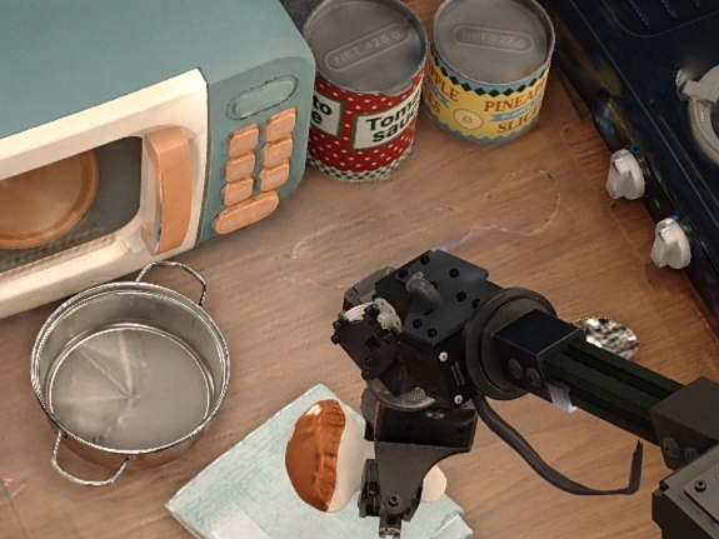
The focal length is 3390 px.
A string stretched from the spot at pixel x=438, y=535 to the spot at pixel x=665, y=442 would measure 37 cm.
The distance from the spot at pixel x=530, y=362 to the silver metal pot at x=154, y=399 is 36 cm.
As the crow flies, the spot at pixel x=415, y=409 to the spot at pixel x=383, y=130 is 26 cm.
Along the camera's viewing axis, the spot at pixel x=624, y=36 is 182 cm out.
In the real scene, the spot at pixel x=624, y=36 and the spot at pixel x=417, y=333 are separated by 42 cm, point to point.
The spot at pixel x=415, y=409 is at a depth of 156 cm.
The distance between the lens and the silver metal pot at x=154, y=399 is 173 cm.
